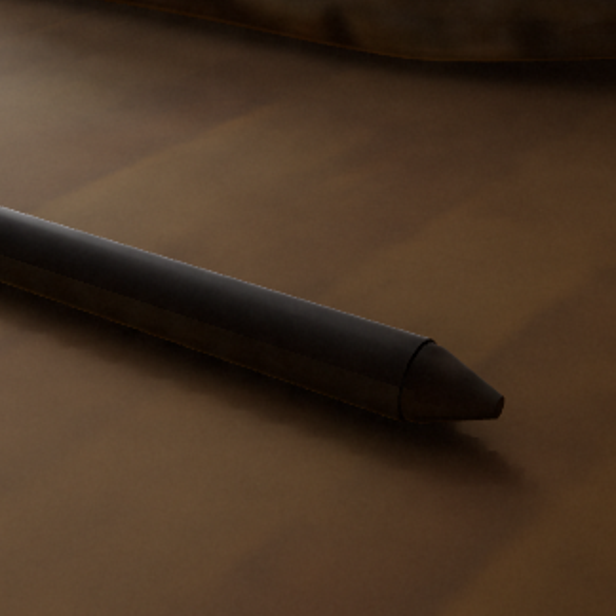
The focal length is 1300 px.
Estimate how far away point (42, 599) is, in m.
0.15
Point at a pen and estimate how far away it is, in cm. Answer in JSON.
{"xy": [225, 326], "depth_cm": 19.0}
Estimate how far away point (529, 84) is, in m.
0.31
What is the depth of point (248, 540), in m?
0.16
